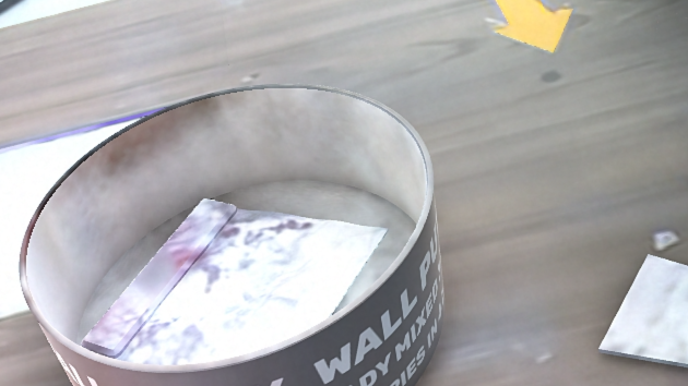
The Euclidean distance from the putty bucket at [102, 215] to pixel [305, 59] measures 20.1 cm.
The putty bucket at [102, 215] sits 53.8 cm from the camera.
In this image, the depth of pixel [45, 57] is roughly 76.1 cm.
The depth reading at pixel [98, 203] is 53.5 cm.
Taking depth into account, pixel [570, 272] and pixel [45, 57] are 41.0 cm apart.
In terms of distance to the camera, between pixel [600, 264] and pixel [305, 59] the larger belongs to pixel [305, 59].
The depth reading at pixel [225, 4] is 76.5 cm.
